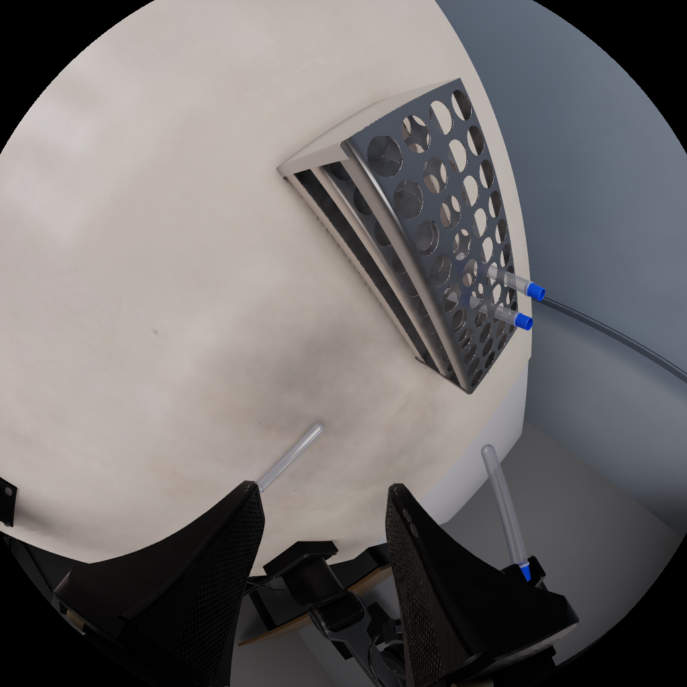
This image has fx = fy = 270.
what depth is the spot at pixel (133, 365) at
Reply in plain English.
Around 6.1 in.
Camera distance of the metal test tube rack seen at (390, 220)? Reply in plain English.
About 4.8 in.
Next, the distance between the metal test tube rack seen at (390, 220) and the spot at pixel (152, 170). Reply in plain English.
I'd say 5.8 in.
which of the spot at pixel (296, 170) and the spot at pixel (374, 316) does the camera see from farther away
Reply in plain English.
Looks like the spot at pixel (374, 316).
Less than 21 in from the camera: is that where the spot at pixel (518, 223) is? (yes/no)
Yes.
the spot at pixel (282, 204) or the spot at pixel (152, 170) nearer to camera
Reply in plain English.
The closer one is the spot at pixel (152, 170).
how far between the spot at pixel (296, 170) and the spot at pixel (282, 204)
Reply in plain English.
~1.4 in
If you measured straight from the spot at pixel (133, 365) to the spot at pixel (257, 298) with a ruler, what would you get? Reply in plain English.
Somewhere around 4.2 in.
